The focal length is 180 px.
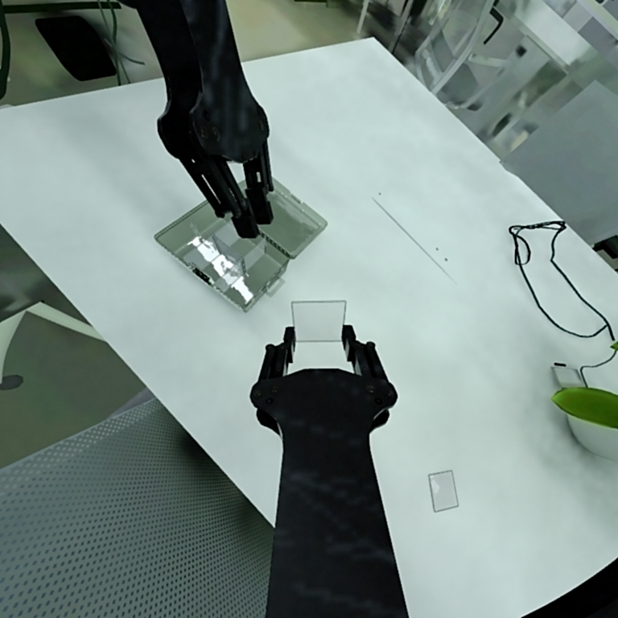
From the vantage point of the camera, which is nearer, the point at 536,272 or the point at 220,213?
the point at 220,213

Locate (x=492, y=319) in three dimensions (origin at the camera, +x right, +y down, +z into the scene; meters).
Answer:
(0.434, 0.026, 0.422)

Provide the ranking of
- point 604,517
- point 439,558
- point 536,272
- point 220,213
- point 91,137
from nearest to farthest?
1. point 220,213
2. point 439,558
3. point 91,137
4. point 604,517
5. point 536,272

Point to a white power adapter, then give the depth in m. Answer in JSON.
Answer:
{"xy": [567, 376], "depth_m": 0.412}

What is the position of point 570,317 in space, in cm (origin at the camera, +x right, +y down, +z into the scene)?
(72.7, 2.3, 49.7)

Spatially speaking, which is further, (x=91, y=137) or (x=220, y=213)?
(x=91, y=137)

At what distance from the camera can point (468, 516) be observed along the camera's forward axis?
292mm

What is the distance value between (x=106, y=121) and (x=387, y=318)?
2.066 feet

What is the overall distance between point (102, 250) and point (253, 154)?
29.8 cm

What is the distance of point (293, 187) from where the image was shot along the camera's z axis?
0.384 m

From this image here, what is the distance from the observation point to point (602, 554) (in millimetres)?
331

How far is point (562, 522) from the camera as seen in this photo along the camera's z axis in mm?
329

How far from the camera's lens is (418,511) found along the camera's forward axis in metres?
0.276

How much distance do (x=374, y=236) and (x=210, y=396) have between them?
0.432m

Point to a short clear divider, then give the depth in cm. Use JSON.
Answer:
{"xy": [308, 326], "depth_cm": 17.3}

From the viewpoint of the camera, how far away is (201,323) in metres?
0.273

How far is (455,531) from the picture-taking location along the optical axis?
0.923ft

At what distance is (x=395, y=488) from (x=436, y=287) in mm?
384

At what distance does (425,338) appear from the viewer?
14.30 inches
